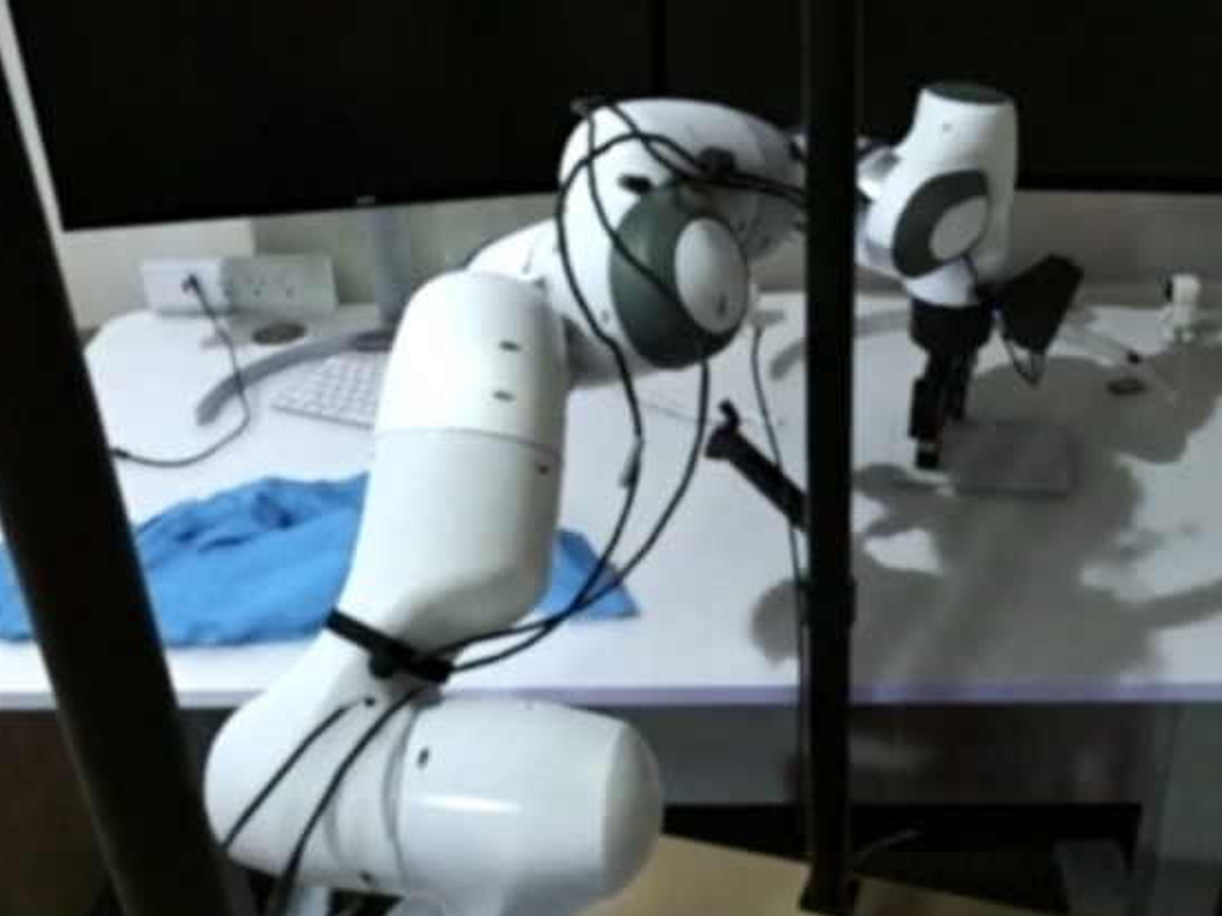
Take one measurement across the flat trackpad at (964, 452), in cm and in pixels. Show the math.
Physical size ≈ 16.1 cm
Opposite edges: (894, 449), (1068, 457)
Size in the image = √((1068 - 894)² + (457 - 449)²) = 174 px
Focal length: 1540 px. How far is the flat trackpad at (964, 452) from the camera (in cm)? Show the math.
Depth = focal length · physical size / size in the image = 1540 · 16.1 / 174 = 142.5 cm
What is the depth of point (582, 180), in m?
0.986
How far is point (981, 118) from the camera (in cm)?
123.0
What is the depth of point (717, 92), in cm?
154.0
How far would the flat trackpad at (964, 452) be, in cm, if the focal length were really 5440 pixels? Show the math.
Depth = focal length · physical size / size in the image = 5440 · 16.1 / 174 = 503.4 cm
